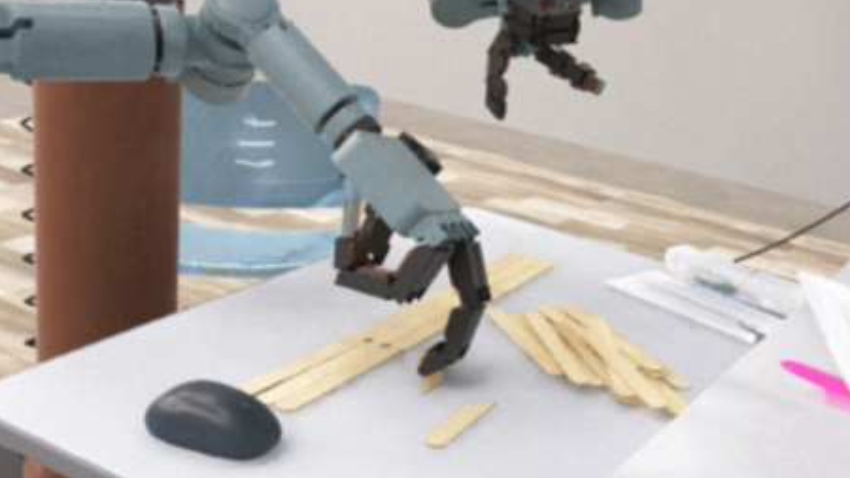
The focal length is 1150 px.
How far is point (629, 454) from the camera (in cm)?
87.7
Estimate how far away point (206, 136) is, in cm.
175.1
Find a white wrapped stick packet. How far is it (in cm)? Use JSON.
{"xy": [767, 286], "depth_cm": 116.6}
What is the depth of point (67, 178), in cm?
122.4
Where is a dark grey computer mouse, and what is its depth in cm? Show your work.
Location: (231, 426)
Edges: (153, 401), (281, 438)
Apparent size = √((281 - 153)² + (438 - 401)²) = 133 px
Actual size ≈ 9.5 cm
Depth = focal length · actual size / apparent size = 1150 · 9.5 / 133 = 82.1 cm
